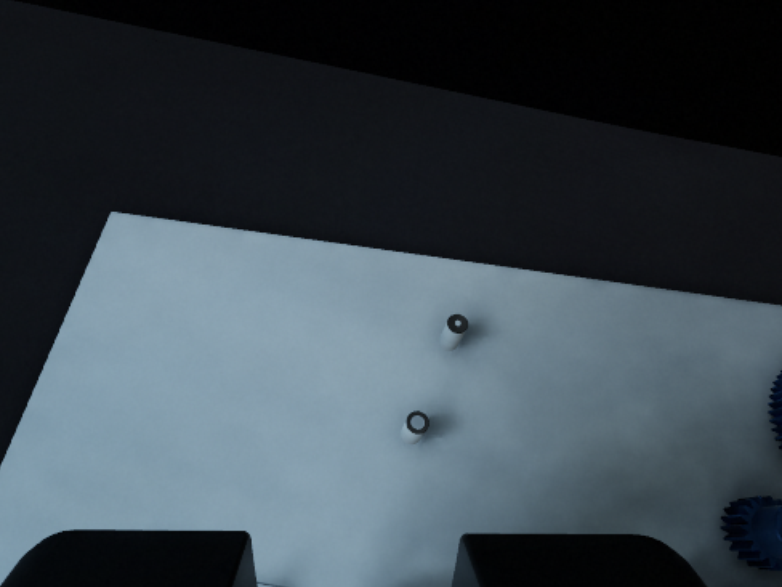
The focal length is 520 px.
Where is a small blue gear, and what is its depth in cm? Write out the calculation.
Location: (757, 533)
Edge pixels: (773, 500), (773, 570)
Span in pixels = 570 - 500 = 70 px
Physical span ≈ 2.1 cm
Distance from the camera = focal length * physical span / span in pixels = 520 * 2.1 / 70 = 15.6 cm
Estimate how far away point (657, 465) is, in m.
0.186
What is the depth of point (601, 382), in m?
0.200
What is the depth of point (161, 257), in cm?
22.3
